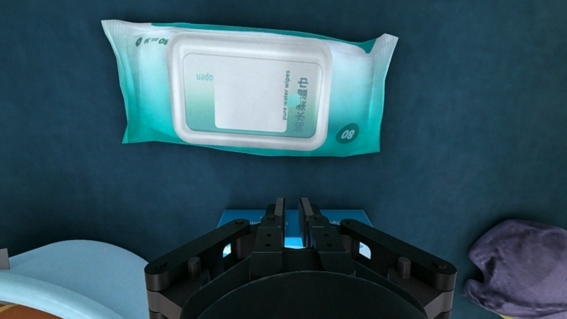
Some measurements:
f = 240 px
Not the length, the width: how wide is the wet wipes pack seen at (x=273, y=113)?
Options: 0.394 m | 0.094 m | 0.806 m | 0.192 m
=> 0.094 m
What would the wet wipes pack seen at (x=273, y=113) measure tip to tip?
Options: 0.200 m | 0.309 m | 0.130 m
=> 0.200 m
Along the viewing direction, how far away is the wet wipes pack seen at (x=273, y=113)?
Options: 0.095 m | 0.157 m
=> 0.157 m
